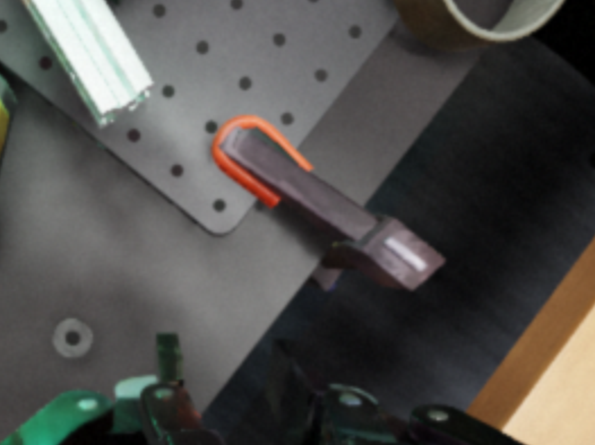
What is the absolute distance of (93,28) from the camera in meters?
0.21

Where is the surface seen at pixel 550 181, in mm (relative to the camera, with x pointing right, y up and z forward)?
(493, 69, 1388)

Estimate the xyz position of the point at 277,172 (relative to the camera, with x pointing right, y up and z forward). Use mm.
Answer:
(-13, 20, 237)

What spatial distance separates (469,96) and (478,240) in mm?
308

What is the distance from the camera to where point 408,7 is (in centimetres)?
27.7

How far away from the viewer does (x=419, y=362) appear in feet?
4.13

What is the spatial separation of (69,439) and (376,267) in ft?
0.55

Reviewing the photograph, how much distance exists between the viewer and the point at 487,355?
1315 mm

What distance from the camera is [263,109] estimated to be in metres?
0.26

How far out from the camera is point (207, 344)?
9.97 inches

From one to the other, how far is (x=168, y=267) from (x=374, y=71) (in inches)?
5.48

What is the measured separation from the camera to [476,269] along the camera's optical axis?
131.6cm

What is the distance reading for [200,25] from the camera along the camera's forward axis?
0.25 m

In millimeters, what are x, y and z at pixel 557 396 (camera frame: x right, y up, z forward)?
(115, -88, 299)

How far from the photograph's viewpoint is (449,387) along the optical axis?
1.28 m
